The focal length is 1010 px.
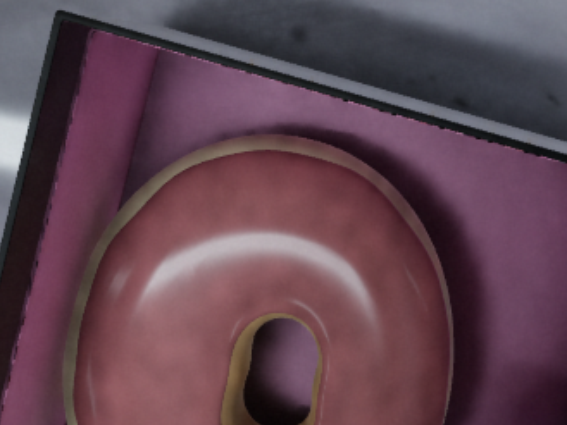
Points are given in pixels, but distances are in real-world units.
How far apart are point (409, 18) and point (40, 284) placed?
10.3 centimetres

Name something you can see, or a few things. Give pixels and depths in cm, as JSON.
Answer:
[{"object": "pink donut", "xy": [355, 243], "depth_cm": 20.8}]

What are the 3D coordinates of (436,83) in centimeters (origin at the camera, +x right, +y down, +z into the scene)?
(3.6, -3.1, 23.7)

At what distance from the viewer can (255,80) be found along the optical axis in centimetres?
23.4

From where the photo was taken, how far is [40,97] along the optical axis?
16.8cm

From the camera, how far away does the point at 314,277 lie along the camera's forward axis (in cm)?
20.9

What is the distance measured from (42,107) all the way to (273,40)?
8.2cm

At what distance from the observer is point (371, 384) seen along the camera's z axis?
0.21m

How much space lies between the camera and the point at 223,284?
0.21 meters

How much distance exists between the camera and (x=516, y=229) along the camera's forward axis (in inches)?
9.19

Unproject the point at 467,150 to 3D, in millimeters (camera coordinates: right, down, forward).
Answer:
(43, -14, 231)

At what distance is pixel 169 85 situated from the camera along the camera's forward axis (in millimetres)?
236

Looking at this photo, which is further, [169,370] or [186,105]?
[186,105]

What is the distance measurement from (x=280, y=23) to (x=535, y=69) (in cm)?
6.2

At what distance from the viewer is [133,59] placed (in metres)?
0.22

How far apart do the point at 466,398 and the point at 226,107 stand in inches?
3.54
